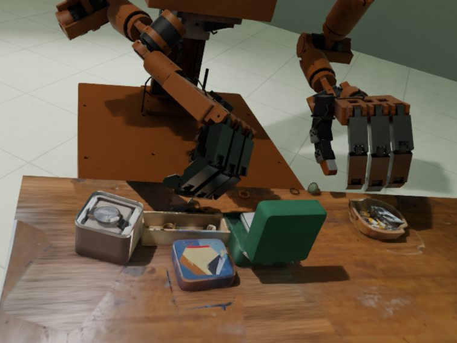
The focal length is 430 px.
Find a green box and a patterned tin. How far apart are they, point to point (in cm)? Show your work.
Green box: at (265, 246), depth ≈ 64.4 cm
Patterned tin: at (214, 260), depth ≈ 68.8 cm
Difference in the image plane ≈ 8.1 cm
Depth difference = 68.8 − 64.4 = 4.4 cm
Distance = √(difference in the image plane² + depth difference²) = √(8.1² + 4.4²) = 9.2 cm
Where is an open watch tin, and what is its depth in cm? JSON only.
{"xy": [112, 245], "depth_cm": 65.1}
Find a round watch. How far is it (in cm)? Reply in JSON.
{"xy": [109, 214], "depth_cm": 66.1}
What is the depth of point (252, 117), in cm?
143.1
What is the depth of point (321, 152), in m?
0.89
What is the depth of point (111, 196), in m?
0.71
